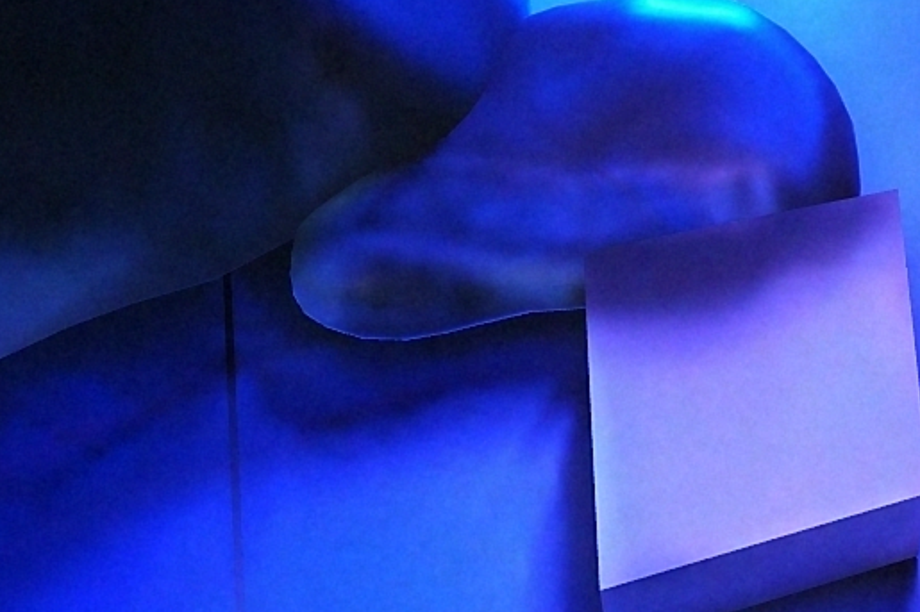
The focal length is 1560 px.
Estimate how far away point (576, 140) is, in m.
0.463
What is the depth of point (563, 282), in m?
0.441
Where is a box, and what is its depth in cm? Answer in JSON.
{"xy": [731, 464], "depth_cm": 38.7}
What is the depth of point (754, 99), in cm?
47.4
